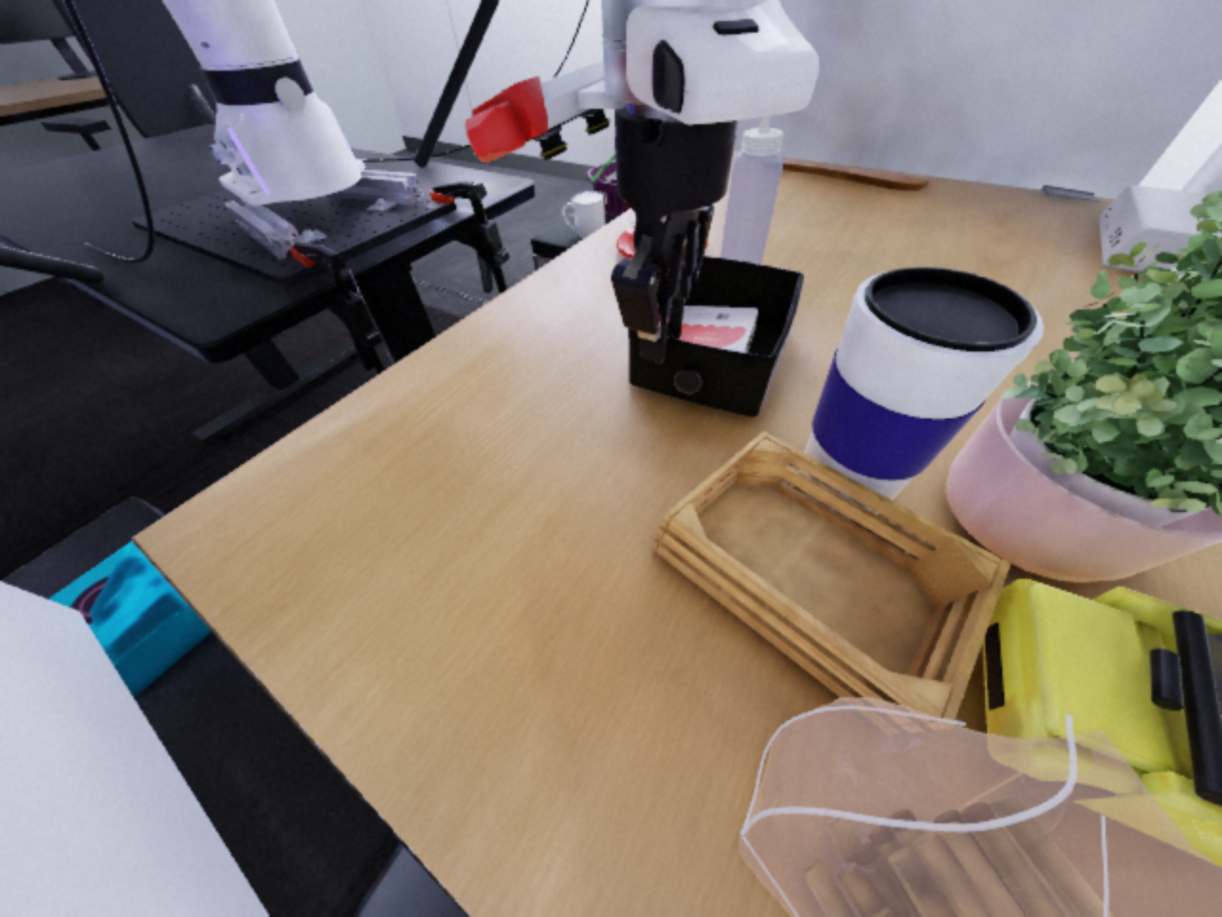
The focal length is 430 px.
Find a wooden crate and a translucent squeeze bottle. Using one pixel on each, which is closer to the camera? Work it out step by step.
Wooden crate: at (741, 549), depth ≈ 31.3 cm
Translucent squeeze bottle: at (751, 207), depth ≈ 45.9 cm
Compare the depths: 31.3 < 45.9
Closer to the camera: wooden crate
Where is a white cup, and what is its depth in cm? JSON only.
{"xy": [865, 394], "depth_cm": 24.8}
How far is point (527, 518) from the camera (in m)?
0.34
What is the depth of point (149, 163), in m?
0.98
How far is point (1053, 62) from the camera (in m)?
0.66
